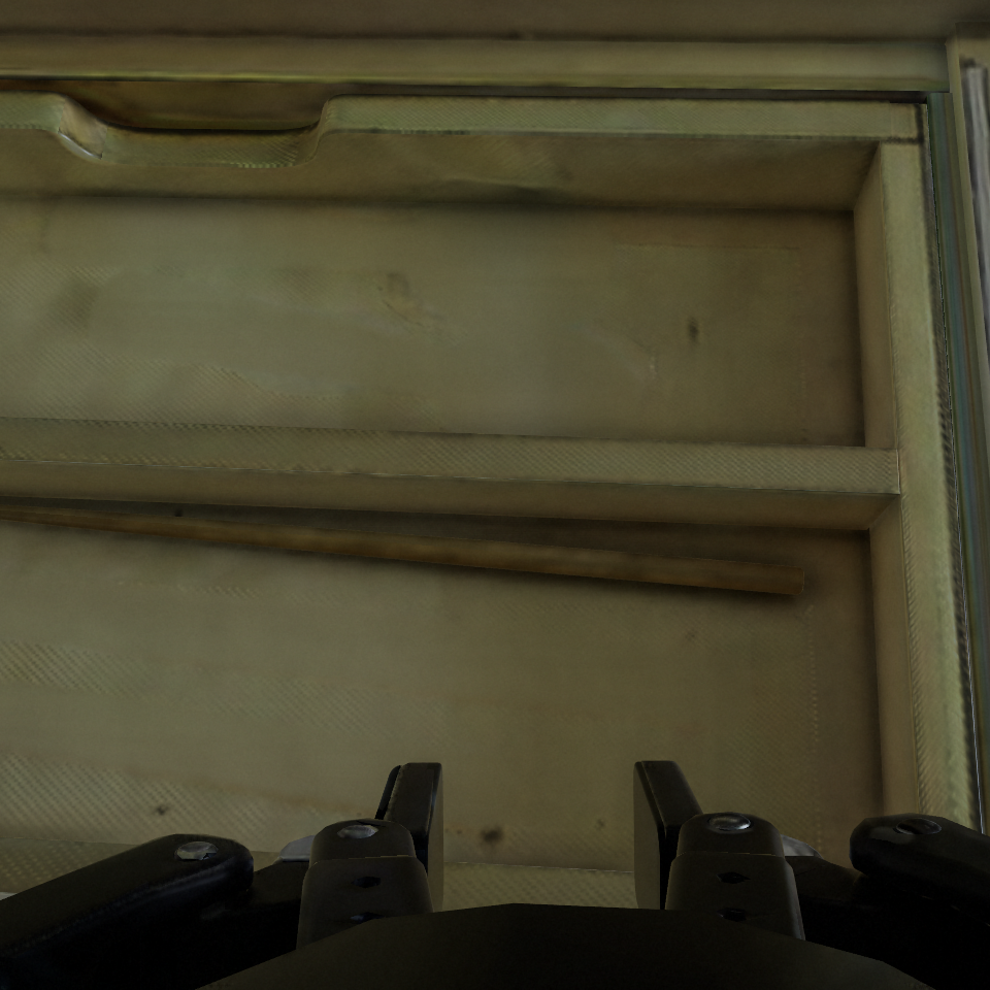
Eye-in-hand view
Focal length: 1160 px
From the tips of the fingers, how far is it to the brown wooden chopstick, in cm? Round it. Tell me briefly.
Roughly 13 centimeters.
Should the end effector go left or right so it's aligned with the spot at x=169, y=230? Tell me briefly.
Easy: left.
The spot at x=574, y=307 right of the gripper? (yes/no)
Yes.
